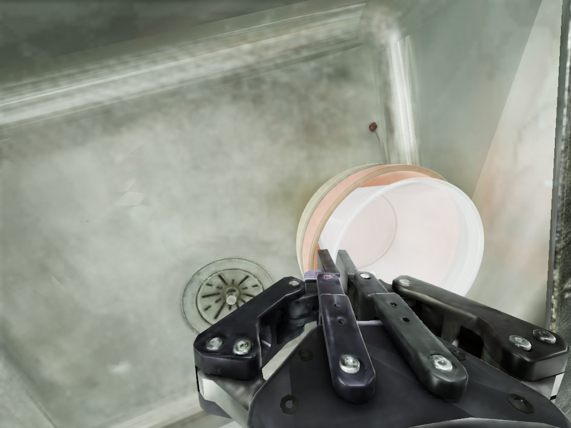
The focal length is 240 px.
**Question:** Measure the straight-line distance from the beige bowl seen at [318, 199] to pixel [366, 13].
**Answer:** 0.193m.

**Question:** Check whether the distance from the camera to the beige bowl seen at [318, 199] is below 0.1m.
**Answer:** Nope.

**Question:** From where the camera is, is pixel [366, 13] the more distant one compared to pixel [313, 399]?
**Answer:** Yep.

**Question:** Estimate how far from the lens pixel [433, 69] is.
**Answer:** 0.216m.

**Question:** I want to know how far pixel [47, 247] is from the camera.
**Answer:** 0.235m.

